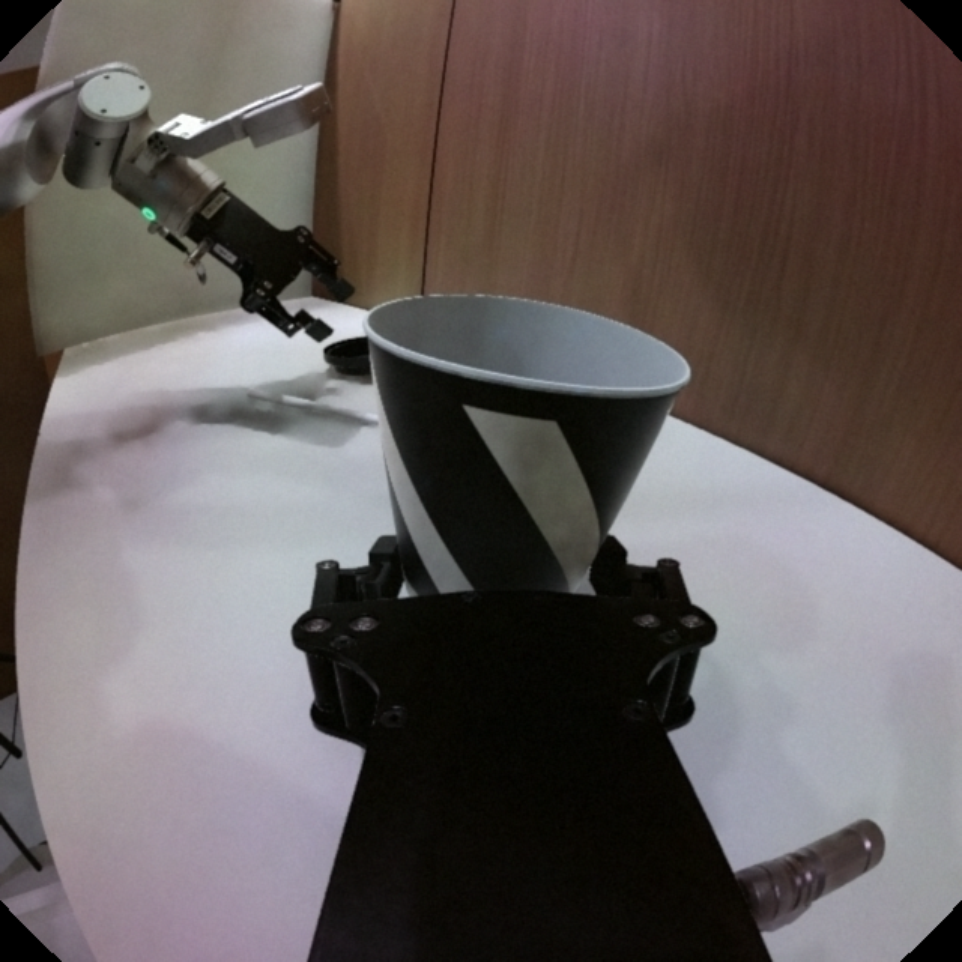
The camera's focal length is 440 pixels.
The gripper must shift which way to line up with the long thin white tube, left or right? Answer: left
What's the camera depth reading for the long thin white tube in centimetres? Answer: approx. 32.1 cm
